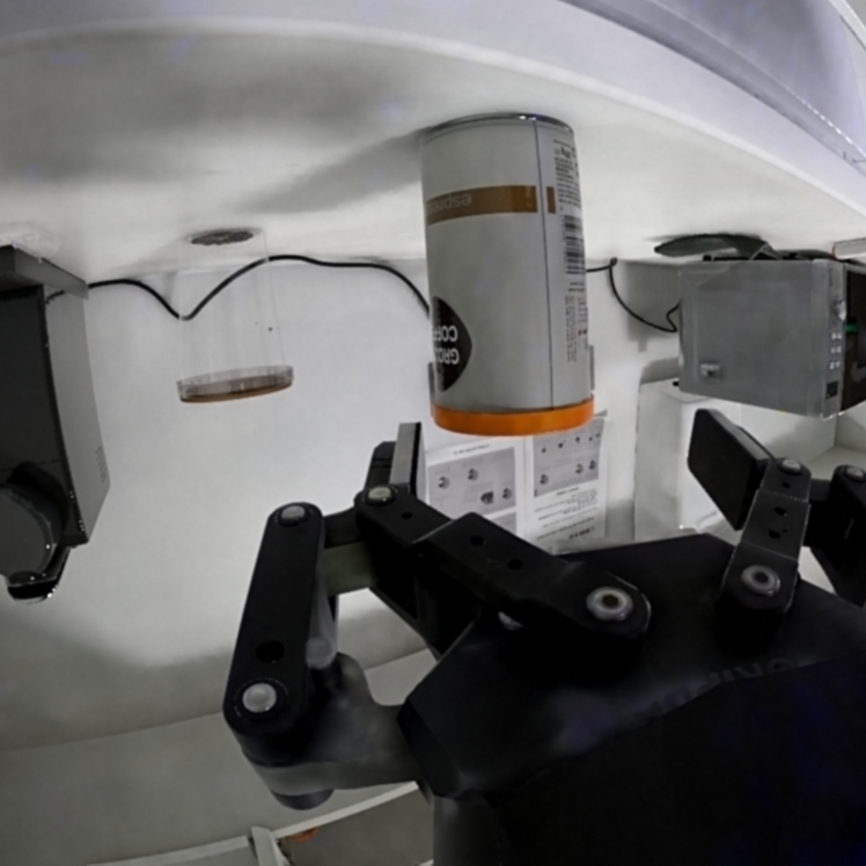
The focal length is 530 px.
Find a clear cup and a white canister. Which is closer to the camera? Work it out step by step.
Clear cup: at (230, 327), depth: about 37.4 cm
White canister: at (515, 255), depth: about 19.6 cm
Depths: 19.6 < 37.4
Closer: white canister
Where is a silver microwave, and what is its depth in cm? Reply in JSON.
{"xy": [839, 344], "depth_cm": 64.6}
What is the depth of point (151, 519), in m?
0.621
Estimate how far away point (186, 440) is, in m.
0.632
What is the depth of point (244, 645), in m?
0.073
